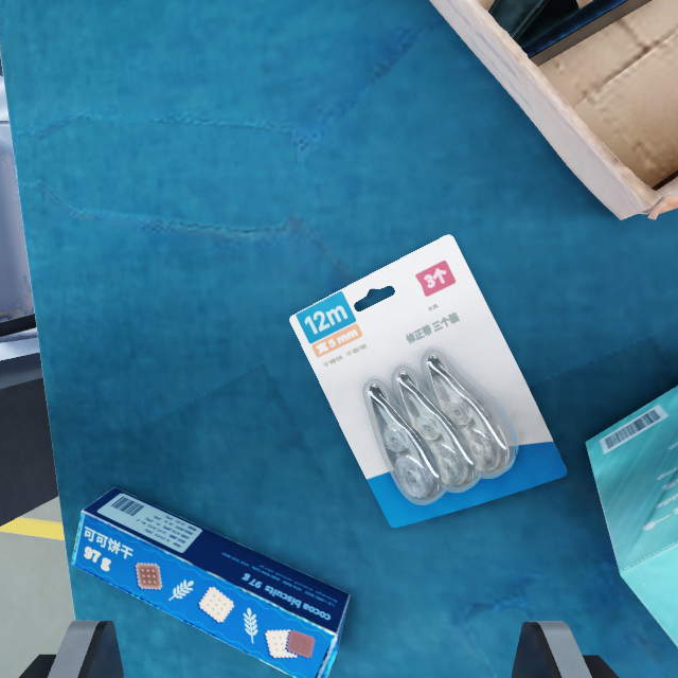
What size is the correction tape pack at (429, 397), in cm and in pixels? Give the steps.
True size ≈ 16.2 cm
Endpoints: (368, 275), (482, 502)
Size in pixels = sqrt((482 - 368)^2 + (502 - 275)^2) = 254 px
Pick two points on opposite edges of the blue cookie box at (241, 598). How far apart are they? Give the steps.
True size ≈ 20.9 cm
Endpoints: (78, 525), (339, 643)
Size in pixels = sqrt((339 - 78)^2 + (643 - 525)^2) = 286 px
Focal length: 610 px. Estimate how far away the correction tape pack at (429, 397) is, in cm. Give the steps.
Distance = focal length * true size / size in pixels = 610 * 16.2 / 254 = 38.9 cm
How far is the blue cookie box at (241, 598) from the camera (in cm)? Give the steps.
Distance = focal length * true size / size in pixels = 610 * 20.9 / 286 = 44.6 cm
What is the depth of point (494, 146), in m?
0.36
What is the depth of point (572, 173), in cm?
35.0
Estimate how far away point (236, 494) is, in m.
0.46
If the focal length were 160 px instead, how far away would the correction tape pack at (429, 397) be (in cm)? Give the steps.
Distance = focal length * true size / size in pixels = 160 * 16.2 / 254 = 10.2 cm
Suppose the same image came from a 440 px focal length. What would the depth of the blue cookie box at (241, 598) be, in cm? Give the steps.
Distance = focal length * true size / size in pixels = 440 * 20.9 / 286 = 32.2 cm
